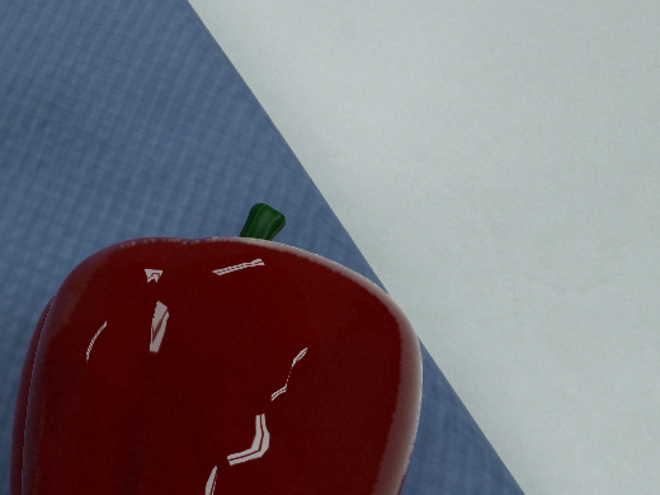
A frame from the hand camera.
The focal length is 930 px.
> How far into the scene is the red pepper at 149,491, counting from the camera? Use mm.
149 mm
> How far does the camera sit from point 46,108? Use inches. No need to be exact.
11 in
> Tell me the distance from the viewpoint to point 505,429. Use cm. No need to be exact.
28 cm
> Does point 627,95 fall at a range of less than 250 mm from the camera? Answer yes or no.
No
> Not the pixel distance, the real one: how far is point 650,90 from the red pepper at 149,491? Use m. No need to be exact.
0.28 m
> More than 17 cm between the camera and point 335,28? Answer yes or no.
Yes
